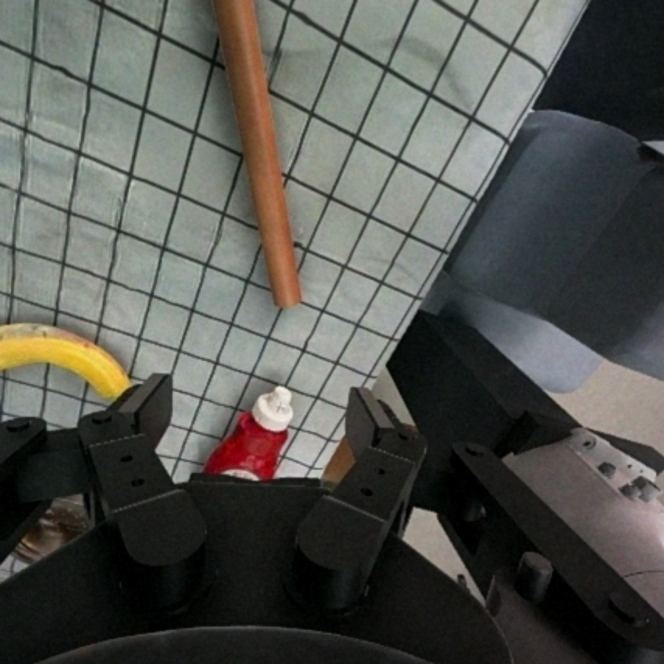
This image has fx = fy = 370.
- How far are the fingers' ends from the yellow banana at 14,350?
Options: 11.5 inches | 6.6 inches | 3.8 inches | 2.2 inches
- 11.5 inches
- Is the tool tip closer to the reddish-brown rod at 263,164 or the spot at pixel 160,150?
Options: the reddish-brown rod at 263,164 | the spot at pixel 160,150
- the reddish-brown rod at 263,164
